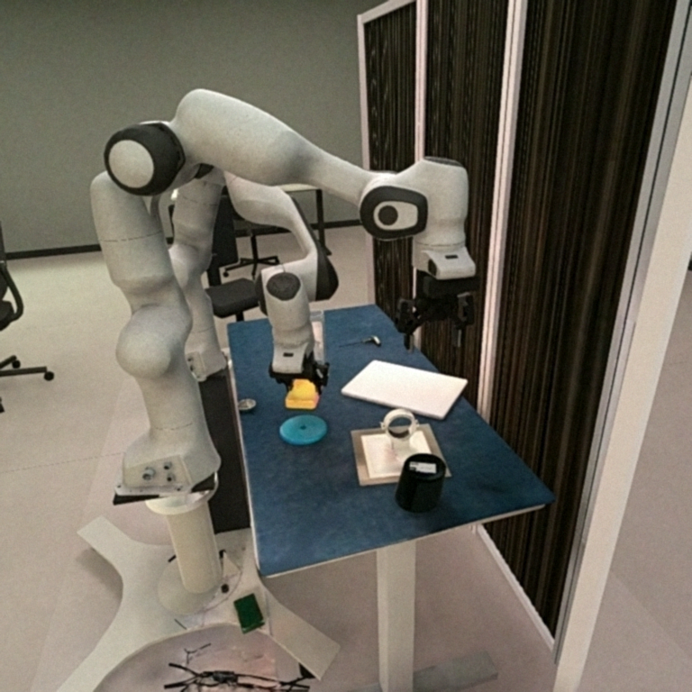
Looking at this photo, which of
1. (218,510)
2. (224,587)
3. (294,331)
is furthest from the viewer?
(218,510)

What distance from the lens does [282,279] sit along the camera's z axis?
39.28 inches

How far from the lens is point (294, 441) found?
3.889ft

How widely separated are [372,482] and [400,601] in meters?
0.31

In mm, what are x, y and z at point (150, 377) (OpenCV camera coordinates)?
(-352, 57, 899)

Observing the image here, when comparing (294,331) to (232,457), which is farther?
(232,457)

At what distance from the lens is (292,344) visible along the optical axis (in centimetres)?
105.5

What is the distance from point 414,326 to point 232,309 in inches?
79.55

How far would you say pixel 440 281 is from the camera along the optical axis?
2.656 feet

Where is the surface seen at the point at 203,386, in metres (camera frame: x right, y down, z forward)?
(-0.434, 0.125, 1.523)

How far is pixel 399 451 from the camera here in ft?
3.63

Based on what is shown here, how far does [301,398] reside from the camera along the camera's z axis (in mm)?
1188

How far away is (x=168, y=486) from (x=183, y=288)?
54.0 cm

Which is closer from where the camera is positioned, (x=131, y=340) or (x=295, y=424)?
(x=131, y=340)

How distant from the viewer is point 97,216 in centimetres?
84.2

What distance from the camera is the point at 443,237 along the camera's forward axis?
81.9 centimetres

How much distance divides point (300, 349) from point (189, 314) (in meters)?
0.24
